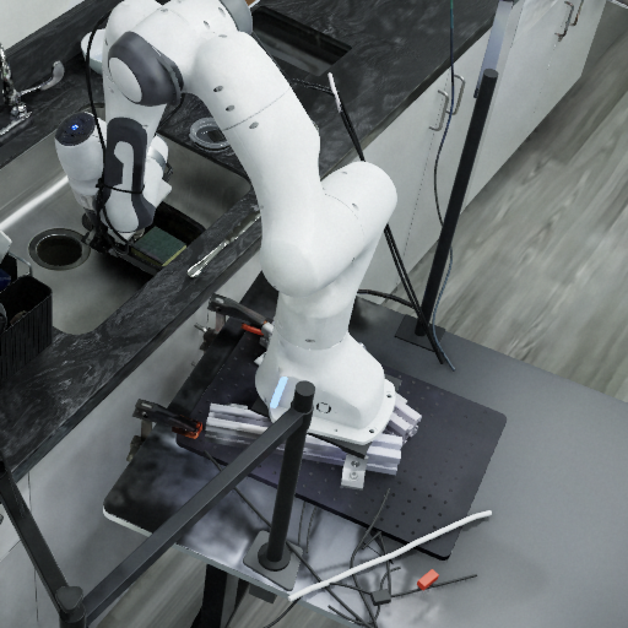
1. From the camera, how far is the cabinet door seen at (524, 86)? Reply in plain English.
Approximately 3.51 meters.
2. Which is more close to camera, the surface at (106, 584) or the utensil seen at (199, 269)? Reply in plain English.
I'd say the surface at (106, 584).
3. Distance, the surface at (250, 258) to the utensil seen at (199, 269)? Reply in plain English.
Close to 0.13 meters.
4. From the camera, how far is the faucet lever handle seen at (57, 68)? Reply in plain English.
Approximately 2.38 meters.
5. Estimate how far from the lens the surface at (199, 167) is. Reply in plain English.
2.44 meters from the camera.
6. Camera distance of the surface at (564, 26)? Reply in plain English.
3.59 meters from the camera.
